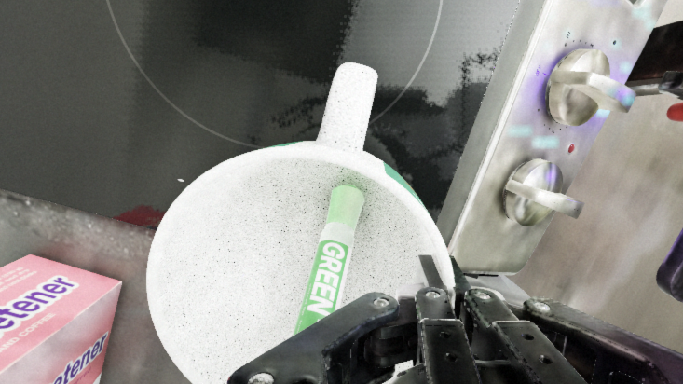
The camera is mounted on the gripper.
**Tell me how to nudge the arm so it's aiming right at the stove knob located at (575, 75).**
99 mm to the right, 99 mm up

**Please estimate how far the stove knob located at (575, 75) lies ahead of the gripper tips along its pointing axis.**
79 mm

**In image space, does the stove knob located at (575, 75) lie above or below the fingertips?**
above

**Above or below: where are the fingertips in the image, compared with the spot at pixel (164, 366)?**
above

